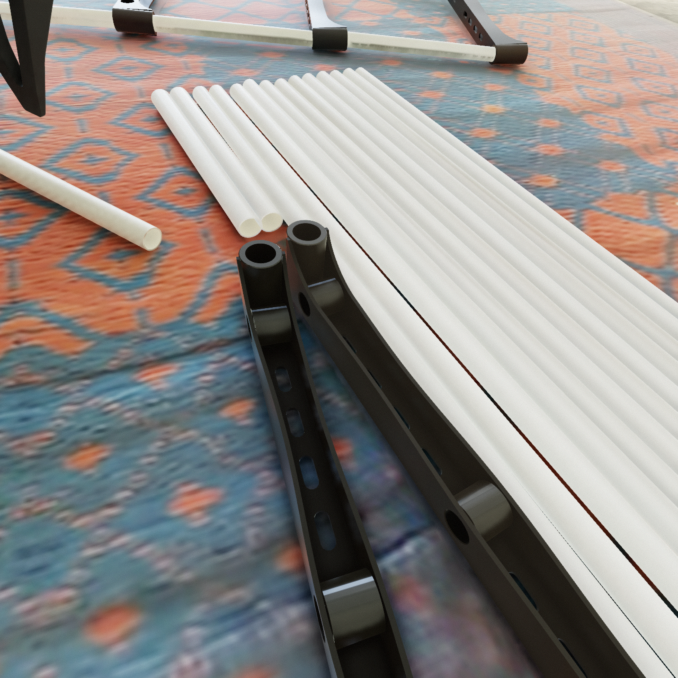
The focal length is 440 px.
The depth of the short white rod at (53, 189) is 0.249 meters.
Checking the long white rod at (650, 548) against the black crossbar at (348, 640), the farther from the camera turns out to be the long white rod.
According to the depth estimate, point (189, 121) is 0.319 meters from the camera.
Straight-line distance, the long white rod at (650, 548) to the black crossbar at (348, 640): 0.112 meters.
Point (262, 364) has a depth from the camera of 0.180 meters.
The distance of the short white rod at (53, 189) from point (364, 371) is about 0.209 meters.
